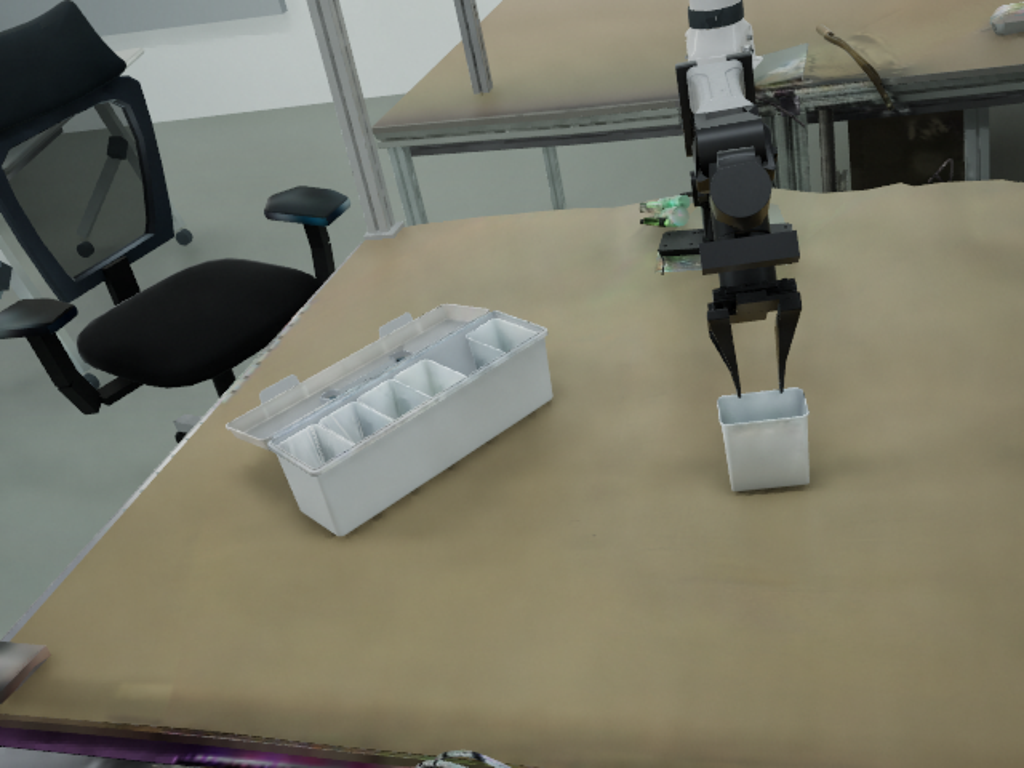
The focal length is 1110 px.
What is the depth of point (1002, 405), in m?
1.239
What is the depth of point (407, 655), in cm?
108.3
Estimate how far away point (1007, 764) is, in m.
0.852
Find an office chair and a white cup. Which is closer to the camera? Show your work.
Office chair: at (194, 336), depth ≈ 246.7 cm
White cup: at (767, 416), depth ≈ 119.5 cm
Depths: 119.5 < 246.7
Answer: white cup
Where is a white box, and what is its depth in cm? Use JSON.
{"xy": [407, 340], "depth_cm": 151.0}
